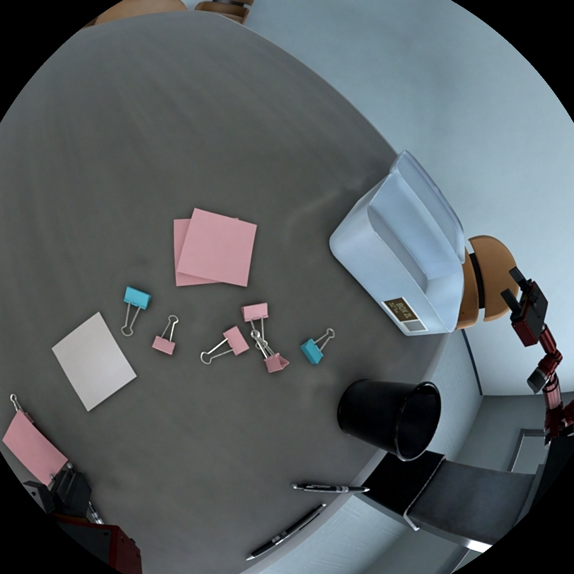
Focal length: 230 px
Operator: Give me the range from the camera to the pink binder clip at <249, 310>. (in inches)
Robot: 8.9
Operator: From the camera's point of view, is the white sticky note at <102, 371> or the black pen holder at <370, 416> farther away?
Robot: black pen holder
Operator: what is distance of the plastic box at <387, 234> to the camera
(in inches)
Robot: 14.2
